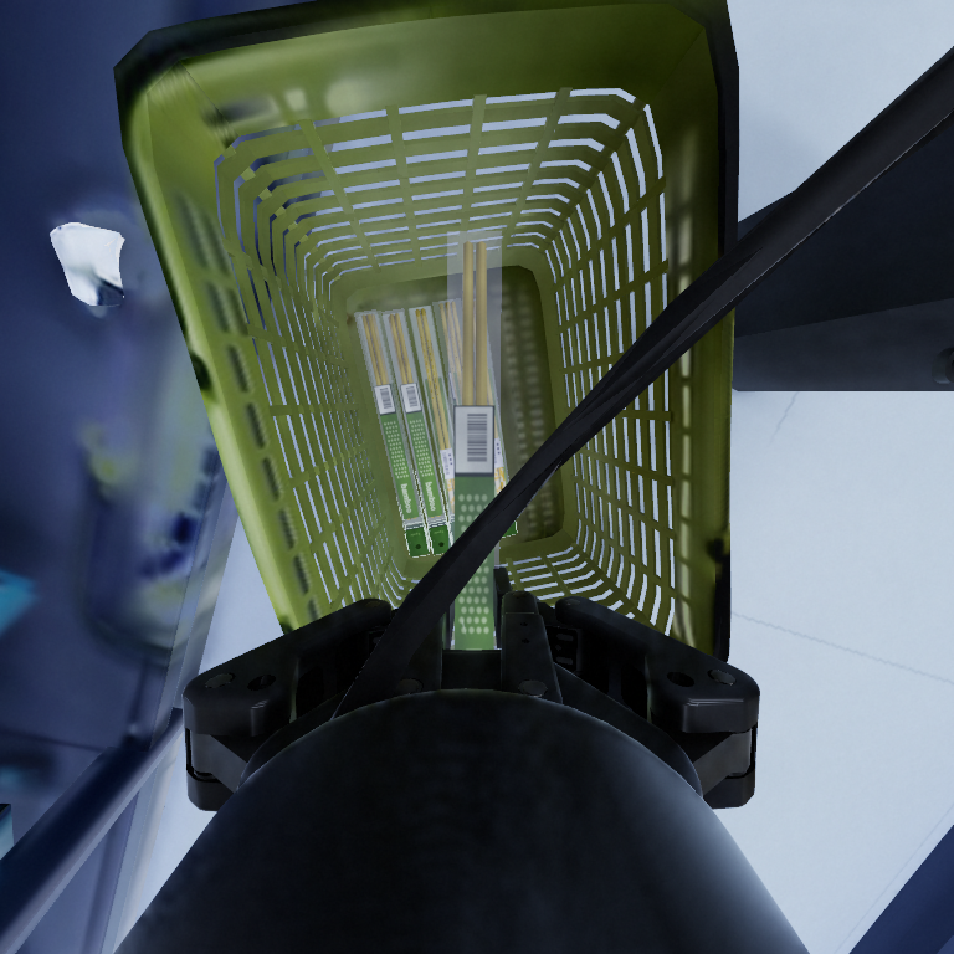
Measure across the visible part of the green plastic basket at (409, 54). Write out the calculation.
Physical size ~ 29.7 cm
Edges: (185, 339), (737, 212)
Size in the image = sqrt((737 - 185)**2 + (339 - 212)**2) = 566 px
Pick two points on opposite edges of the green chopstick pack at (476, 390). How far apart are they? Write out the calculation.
Physical size ~ 2.4 cm
Edges: (448, 390), (500, 390)
Size in the image = 500 - 448 = 52 px
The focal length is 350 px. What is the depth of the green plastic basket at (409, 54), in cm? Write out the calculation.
Distance from the camera = focal length * physical size / size in the image = 350 * 29.7 / 566 = 18.4 cm
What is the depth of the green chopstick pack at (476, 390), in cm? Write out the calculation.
Distance from the camera = focal length * physical size / size in the image = 350 * 2.4 / 52 = 16.2 cm
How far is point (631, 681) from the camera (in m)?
0.105
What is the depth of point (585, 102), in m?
0.210
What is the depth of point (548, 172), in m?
0.262
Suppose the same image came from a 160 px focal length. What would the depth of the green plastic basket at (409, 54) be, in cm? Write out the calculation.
Distance from the camera = focal length * physical size / size in the image = 160 * 29.7 / 566 = 8.4 cm
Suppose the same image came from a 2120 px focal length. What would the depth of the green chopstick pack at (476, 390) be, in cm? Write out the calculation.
Distance from the camera = focal length * physical size / size in the image = 2120 * 2.4 / 52 = 97.8 cm
